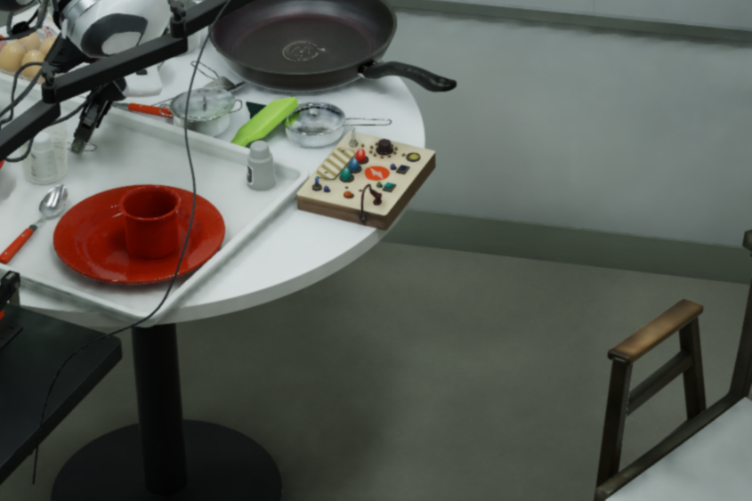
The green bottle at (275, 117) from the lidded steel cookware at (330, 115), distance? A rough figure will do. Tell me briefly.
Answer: My estimate is 0.1 meters.
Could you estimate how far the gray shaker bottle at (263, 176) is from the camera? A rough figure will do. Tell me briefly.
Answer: 4.4 meters from the camera.
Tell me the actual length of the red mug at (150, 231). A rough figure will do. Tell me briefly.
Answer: Around 0.1 meters long.
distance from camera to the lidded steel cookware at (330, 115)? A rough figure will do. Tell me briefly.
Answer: I'd say 4.5 meters.
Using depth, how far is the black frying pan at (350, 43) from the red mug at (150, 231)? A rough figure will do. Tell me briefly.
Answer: That's roughly 0.7 meters.
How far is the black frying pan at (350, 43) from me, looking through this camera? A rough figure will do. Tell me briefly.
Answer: It's about 4.7 meters away.
